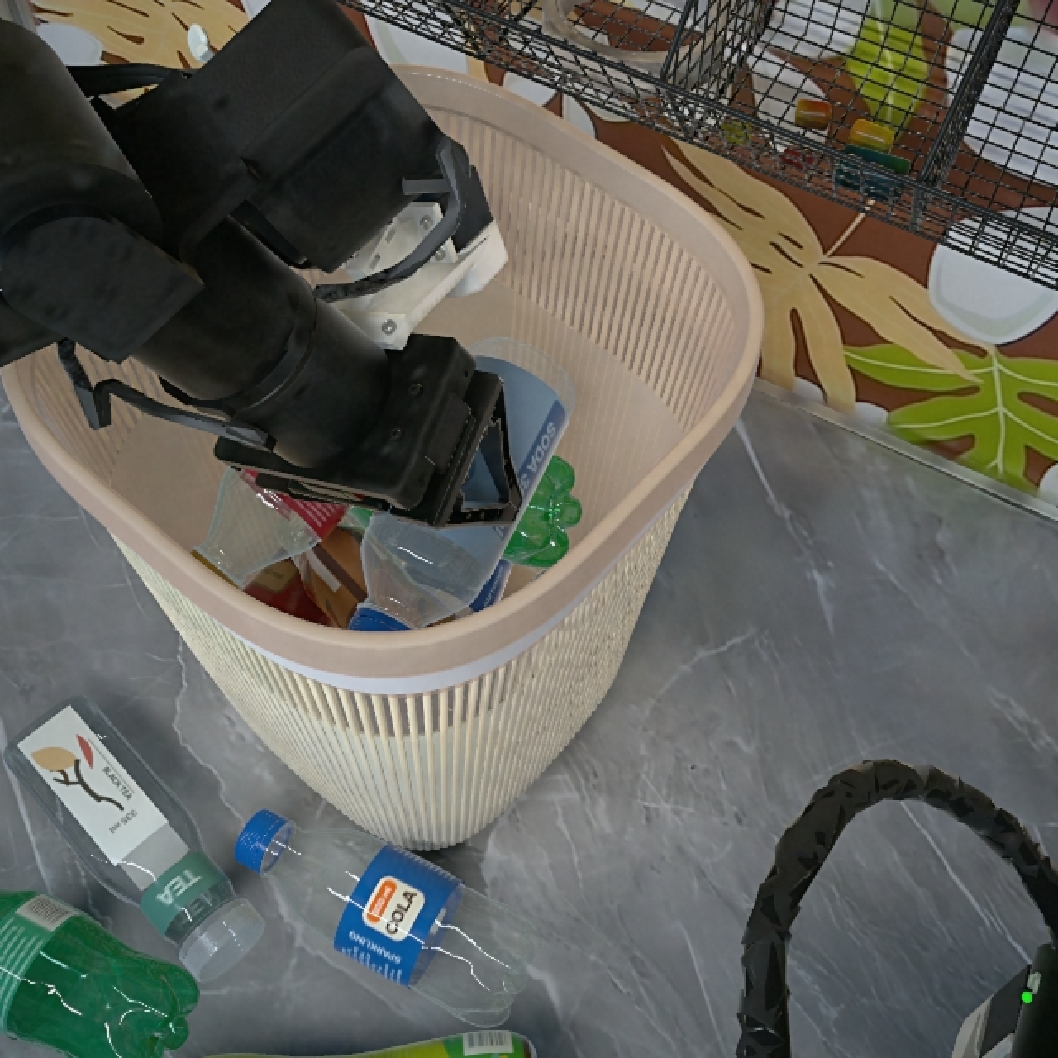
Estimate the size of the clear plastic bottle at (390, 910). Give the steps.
Physical size ≈ 14.5 cm
Edges: (269, 843), (525, 984)
Size in the image = √((525 - 269)² + (984 - 843)²) = 292 px
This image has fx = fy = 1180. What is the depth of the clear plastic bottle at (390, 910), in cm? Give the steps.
Distance from the camera = focal length · physical size / size in the image = 1180 · 14.5 / 292 = 58.6 cm
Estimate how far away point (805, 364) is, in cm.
80.7
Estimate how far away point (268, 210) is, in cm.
35.8
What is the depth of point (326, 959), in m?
0.599
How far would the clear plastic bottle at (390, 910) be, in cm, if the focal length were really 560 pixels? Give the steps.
Distance from the camera = focal length · physical size / size in the image = 560 · 14.5 / 292 = 27.8 cm
